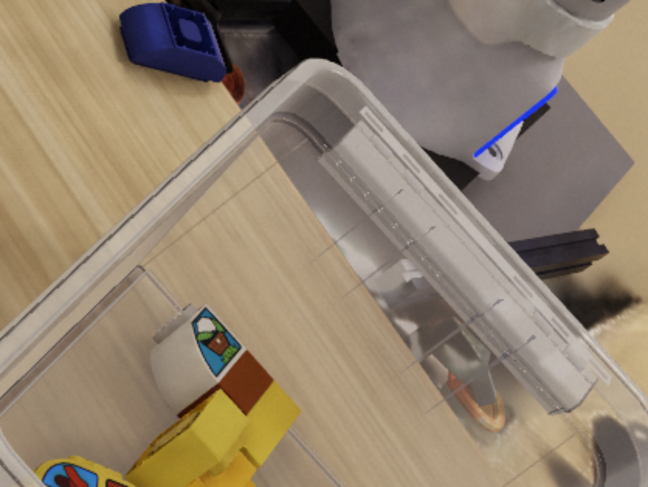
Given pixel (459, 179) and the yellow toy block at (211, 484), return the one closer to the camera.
That's the yellow toy block at (211, 484).
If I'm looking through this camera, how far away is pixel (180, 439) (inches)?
Estimated at 28.0 in.
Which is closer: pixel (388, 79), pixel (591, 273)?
Pixel (388, 79) is closer to the camera.
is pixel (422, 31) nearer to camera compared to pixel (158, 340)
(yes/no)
No.
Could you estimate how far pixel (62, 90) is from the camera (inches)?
Roughly 33.5 in.
